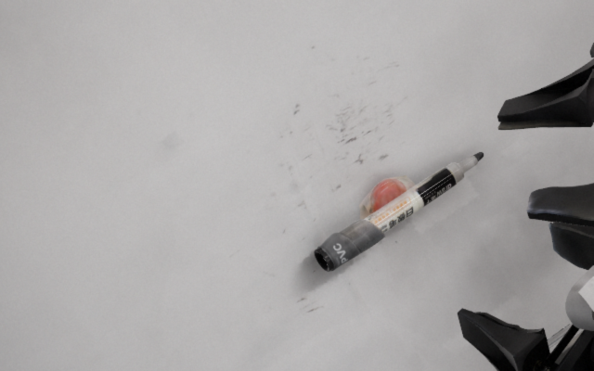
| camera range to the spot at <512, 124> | 1.15 m |
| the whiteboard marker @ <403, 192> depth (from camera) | 1.21 m |
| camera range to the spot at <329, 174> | 1.20 m |
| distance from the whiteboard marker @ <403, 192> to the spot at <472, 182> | 0.08 m |
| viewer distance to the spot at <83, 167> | 1.11 m |
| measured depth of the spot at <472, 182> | 1.27 m |
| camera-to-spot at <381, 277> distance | 1.25 m |
